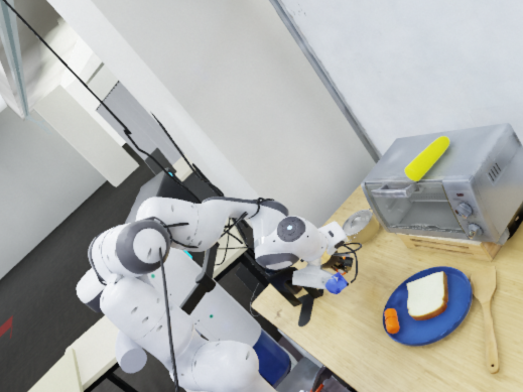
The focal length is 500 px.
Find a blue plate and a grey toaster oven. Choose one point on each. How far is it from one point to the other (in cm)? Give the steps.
Blue plate: at (428, 328), depth ≈ 122.5 cm
Grey toaster oven: at (460, 184), depth ≈ 114.5 cm
Difference across the image ≈ 34.4 cm
Depth difference = 122.5 − 114.5 = 8.0 cm
Distance = √(difference across the image² + depth difference²) = √(34.4² + 8.0²) = 35.3 cm
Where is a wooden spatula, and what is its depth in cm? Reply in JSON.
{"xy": [486, 291], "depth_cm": 118.4}
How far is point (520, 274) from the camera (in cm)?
116.7
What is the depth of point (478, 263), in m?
1.278
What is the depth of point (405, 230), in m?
1.425
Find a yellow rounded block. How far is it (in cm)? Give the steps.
Location: (430, 152)
Edges: (408, 177), (448, 137)
Span in the image = √((448 − 408)² + (177 − 137)²) = 57 px
Real span ≈ 14.4 cm
Distance = focal length × real span ÷ span in the image = 500 × 14.4 ÷ 57 = 126.3 cm
